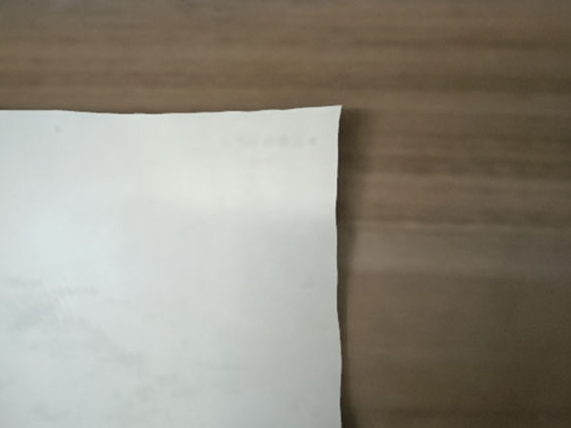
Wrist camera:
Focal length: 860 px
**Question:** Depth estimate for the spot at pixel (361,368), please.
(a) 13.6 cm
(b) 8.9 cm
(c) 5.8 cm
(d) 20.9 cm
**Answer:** (d)

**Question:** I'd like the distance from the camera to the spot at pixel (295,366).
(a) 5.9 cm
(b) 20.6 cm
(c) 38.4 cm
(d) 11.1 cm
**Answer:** (b)

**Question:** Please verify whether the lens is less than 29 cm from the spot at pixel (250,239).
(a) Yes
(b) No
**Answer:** (a)

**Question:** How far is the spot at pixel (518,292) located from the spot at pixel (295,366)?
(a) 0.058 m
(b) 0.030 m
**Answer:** (a)

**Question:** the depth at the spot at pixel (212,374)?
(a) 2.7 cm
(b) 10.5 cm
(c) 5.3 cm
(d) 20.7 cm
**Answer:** (d)

